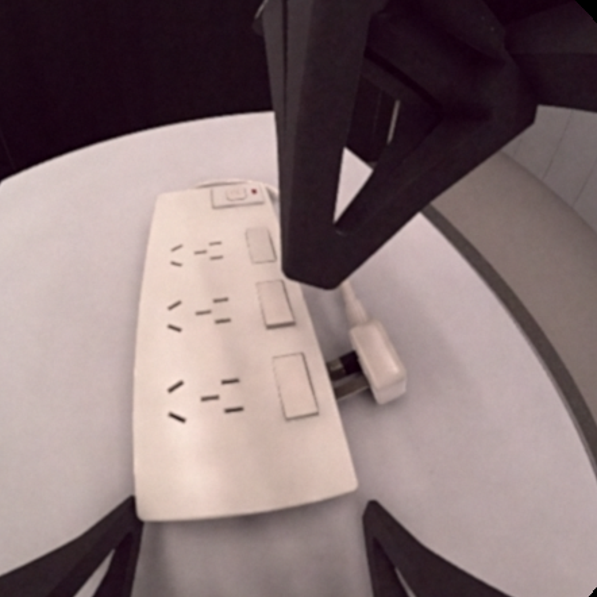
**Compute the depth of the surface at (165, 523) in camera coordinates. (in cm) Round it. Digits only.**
10

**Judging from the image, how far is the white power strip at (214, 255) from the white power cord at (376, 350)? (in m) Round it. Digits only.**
0.10

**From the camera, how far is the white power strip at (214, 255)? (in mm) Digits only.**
165

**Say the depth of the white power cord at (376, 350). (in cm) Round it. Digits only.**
13

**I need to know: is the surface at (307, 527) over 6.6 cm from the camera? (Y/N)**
Y.

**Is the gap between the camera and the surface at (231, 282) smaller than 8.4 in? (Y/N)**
Y.

